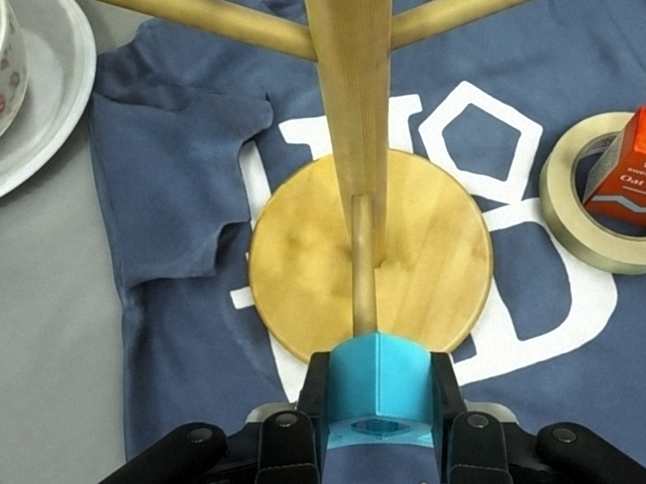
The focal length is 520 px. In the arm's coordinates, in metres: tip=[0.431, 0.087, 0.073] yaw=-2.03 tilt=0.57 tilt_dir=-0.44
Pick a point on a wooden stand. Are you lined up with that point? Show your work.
Wooden stand: pixel (327, 271)
Where the gripper would land: (380, 385)
Gap right in the image ≈ -0.035 m
Gap up in the image ≈ 0.081 m
Image right, in the arm's axes = (cos(yaw), sin(yaw)) = (cos(-2.03), sin(-2.03)) = (-0.443, -0.896)
Image up, in the arm's axes = (-sin(yaw), cos(yaw)) = (0.896, -0.443)
Move = gap right · image right + gap up · image up = -0.035 · (-0.443, -0.896) + 0.081 · (0.896, -0.443) = (0.088, -0.005) m
Goal = tip + move = (0.431, 0.087) + (0.088, -0.005) = (0.519, 0.082) m
Length of the move = √(0.088² + (-0.005)²) = 0.088 m
Lined up (within 0.02 m)? 0.088 ≥ 0.02, so no
